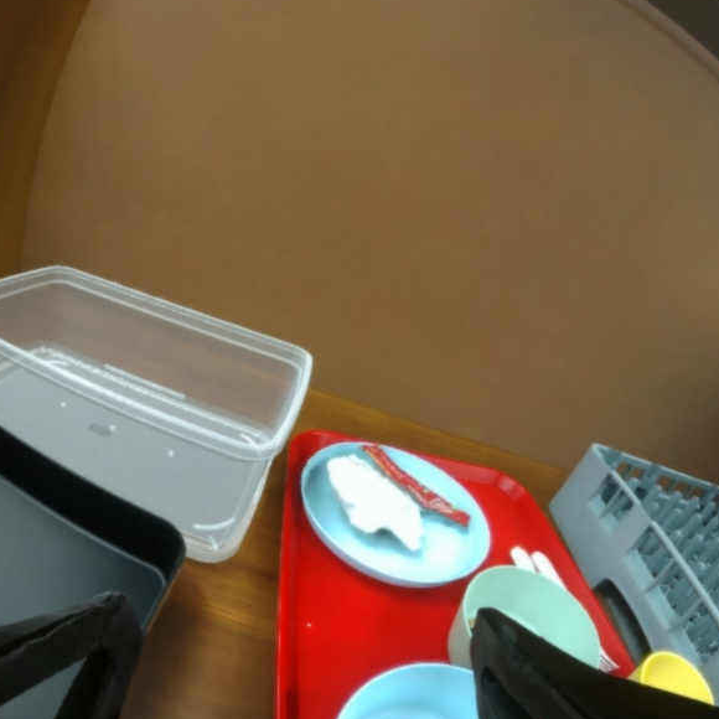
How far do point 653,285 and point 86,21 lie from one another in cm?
102.4

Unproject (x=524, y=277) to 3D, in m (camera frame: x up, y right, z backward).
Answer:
(0.113, 0.228, -0.519)

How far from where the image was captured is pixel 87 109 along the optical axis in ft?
1.473

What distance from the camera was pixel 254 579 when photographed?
0.251 metres

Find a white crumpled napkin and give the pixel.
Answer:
(397,511)

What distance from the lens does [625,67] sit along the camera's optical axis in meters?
0.406

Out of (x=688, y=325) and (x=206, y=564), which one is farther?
(x=688, y=325)

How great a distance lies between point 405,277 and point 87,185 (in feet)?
1.677

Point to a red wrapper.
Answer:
[397, 477]

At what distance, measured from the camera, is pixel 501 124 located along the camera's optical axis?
0.455 m

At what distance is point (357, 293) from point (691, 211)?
22.11 inches

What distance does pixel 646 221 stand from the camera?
48.1 centimetres

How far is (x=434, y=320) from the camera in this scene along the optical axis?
543 mm

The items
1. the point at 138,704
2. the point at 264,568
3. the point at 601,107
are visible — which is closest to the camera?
the point at 138,704

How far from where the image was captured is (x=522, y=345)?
1.801ft

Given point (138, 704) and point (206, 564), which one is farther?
point (206, 564)

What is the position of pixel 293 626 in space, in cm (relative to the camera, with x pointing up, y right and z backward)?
(-16.9, -4.1, -21.6)

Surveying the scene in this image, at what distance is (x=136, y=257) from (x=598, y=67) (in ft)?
2.440

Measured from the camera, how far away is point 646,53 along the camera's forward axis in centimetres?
39.2
